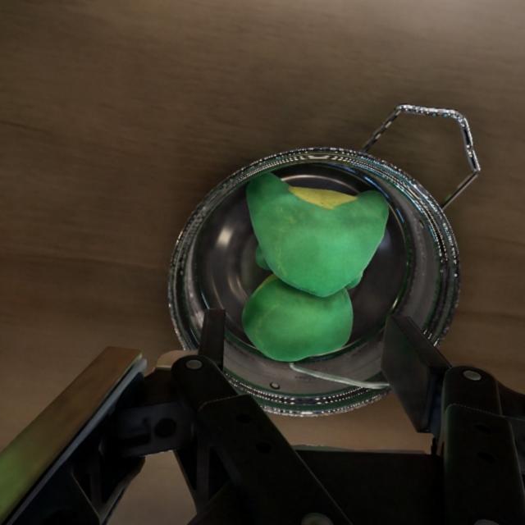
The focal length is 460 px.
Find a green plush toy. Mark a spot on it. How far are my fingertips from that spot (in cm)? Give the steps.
Where the fingertips would meet: at (302, 332), depth ≈ 16.9 cm
Green plush toy: at (311, 292), depth ≈ 15.7 cm
Forward = object depth − fingertip depth = 15.7 − 16.9 = -1.2 cm
Right of the fingertips ≈ 0.1 cm
Down from the fingertips ≈ -1.5 cm
Total distance = √(forward² + right² + down²) = √((-1.2)² + 0.1² + (-1.5)²) = 1.9 cm
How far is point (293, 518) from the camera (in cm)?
6.9
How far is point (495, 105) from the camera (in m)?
0.165
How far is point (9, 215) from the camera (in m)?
0.185
